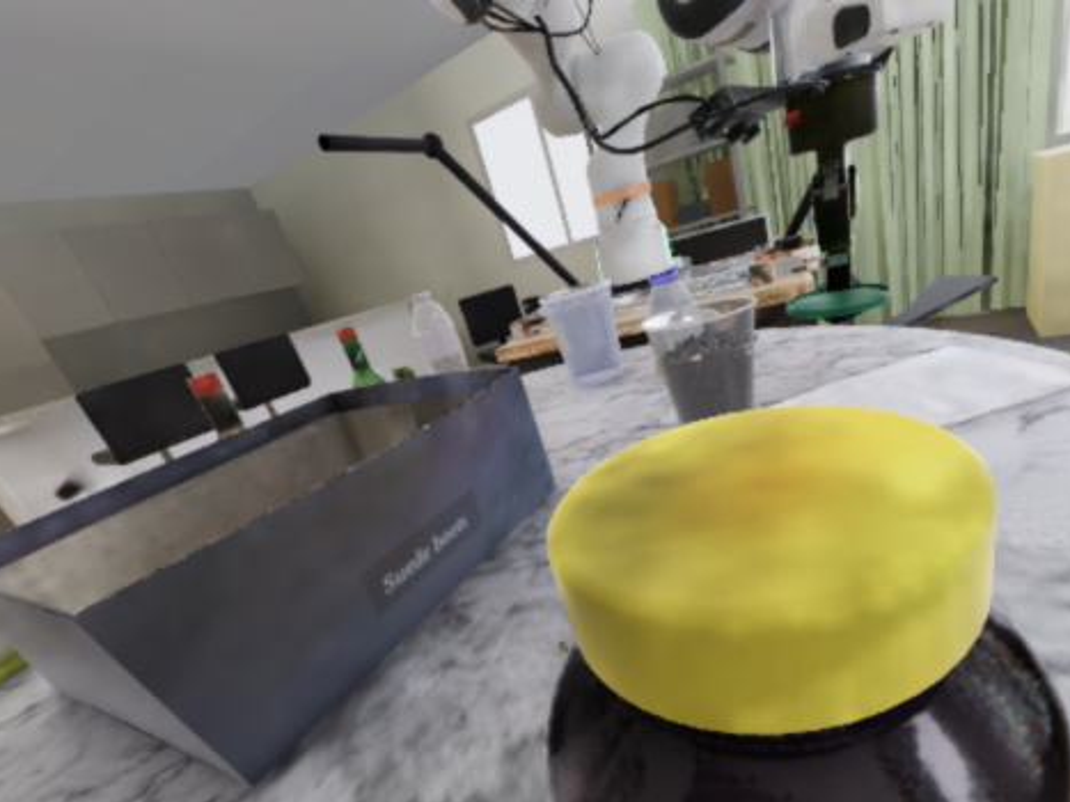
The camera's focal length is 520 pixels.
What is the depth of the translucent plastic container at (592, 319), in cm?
75.5
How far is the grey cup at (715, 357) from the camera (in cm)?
41.7
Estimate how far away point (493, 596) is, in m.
0.35
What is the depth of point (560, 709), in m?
0.08
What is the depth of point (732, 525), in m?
0.06
